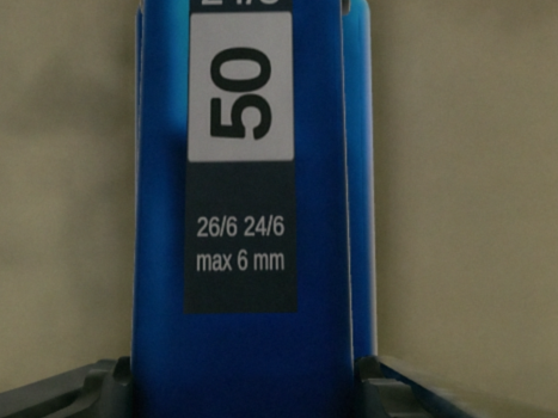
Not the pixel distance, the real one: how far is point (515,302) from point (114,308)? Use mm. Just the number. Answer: 64
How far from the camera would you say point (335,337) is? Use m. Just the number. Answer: 0.091
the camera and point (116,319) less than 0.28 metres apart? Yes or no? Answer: yes
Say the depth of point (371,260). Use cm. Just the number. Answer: 12.7
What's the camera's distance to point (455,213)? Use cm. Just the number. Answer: 14.0
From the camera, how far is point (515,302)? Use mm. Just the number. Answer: 140
